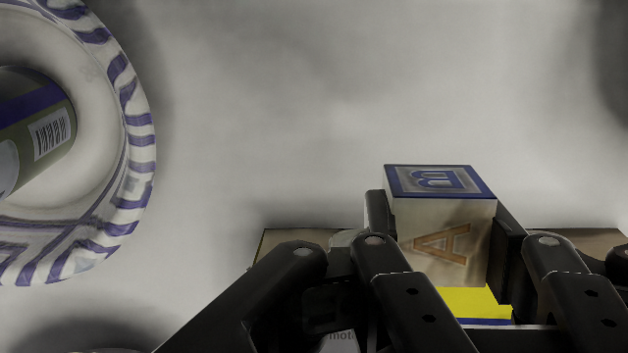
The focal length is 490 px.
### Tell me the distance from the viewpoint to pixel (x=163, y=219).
Roughly 26.1 cm.

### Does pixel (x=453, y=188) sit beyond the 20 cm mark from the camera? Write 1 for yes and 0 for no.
0

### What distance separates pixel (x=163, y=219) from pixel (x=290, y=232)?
Roughly 6.9 cm.

